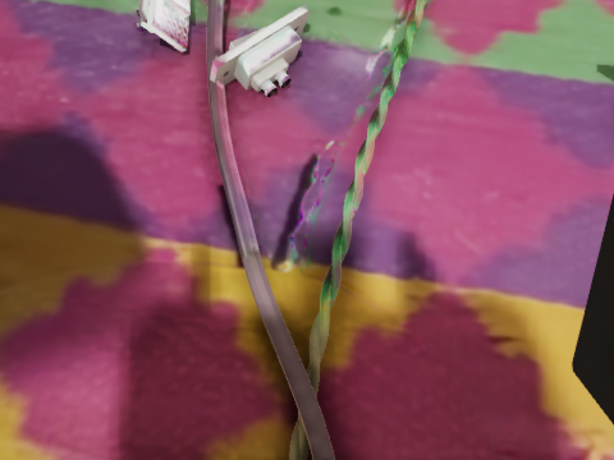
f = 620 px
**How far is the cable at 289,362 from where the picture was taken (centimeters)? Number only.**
23.3

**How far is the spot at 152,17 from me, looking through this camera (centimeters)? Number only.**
28.1

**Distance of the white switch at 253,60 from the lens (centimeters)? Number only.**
27.8

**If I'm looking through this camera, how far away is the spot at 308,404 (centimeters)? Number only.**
22.8

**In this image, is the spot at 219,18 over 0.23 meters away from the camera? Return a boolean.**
True

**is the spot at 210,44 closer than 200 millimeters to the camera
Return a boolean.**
False

